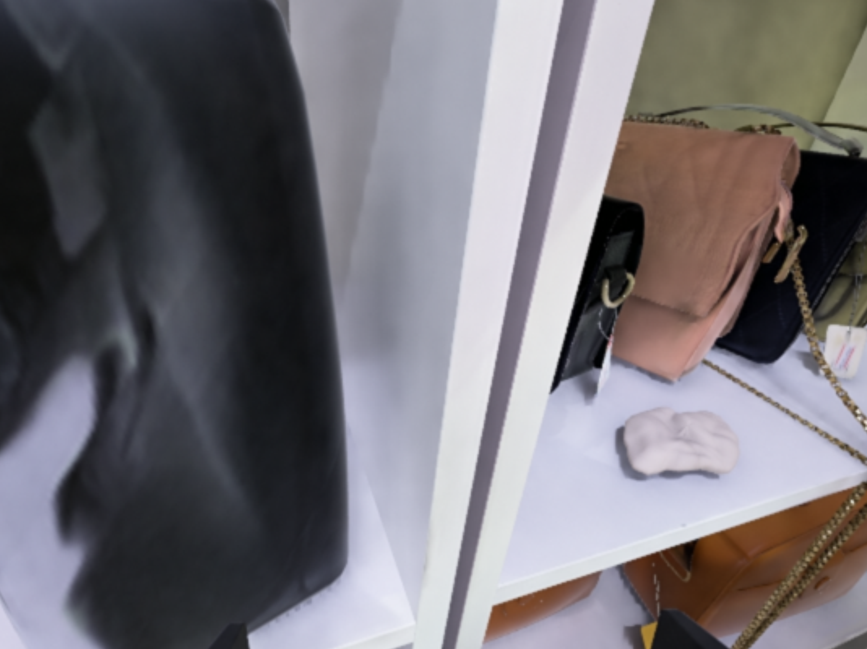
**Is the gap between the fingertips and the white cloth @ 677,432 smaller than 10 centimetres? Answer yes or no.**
No

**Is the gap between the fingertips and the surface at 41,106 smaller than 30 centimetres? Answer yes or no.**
Yes

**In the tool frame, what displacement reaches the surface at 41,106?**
Left 6.9 centimetres / up 9.5 centimetres / forward 2.0 centimetres

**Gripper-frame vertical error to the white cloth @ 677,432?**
Down 6.9 centimetres

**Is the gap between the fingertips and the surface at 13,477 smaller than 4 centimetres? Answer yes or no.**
No

